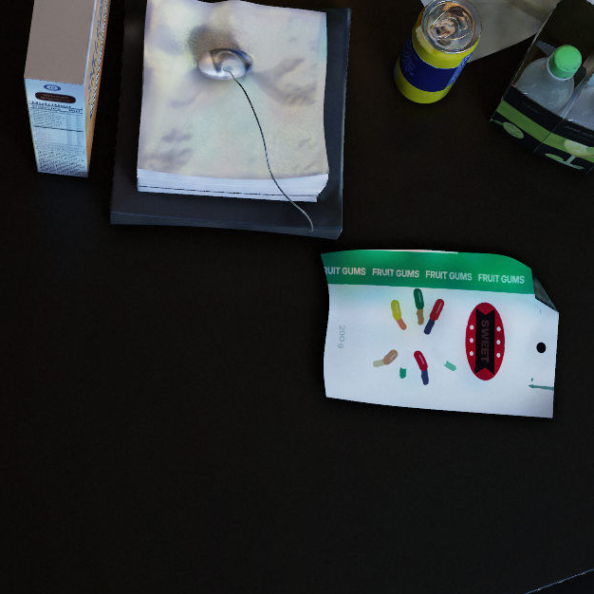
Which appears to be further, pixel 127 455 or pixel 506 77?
pixel 506 77

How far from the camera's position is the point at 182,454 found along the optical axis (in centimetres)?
153.3

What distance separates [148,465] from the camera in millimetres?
1528

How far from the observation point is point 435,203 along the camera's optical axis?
160.1cm

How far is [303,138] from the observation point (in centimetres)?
150.2

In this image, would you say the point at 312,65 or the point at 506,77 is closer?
the point at 312,65

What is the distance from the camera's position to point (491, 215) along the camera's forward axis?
160.5 cm

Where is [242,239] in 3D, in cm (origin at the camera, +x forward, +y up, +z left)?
(157.6, 5.3, 5.0)

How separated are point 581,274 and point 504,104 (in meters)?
0.178

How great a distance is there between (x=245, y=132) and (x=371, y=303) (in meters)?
0.197

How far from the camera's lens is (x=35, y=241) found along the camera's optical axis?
1.555 m

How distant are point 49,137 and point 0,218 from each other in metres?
0.139

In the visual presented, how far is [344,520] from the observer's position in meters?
1.537

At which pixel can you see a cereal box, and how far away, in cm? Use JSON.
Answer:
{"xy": [80, 27], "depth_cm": 130.2}

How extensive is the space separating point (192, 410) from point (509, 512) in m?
0.301

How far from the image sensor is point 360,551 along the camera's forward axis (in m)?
1.533

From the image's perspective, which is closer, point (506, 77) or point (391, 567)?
point (391, 567)

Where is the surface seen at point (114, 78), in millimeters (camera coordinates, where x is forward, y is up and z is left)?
(1592, 205, 171)
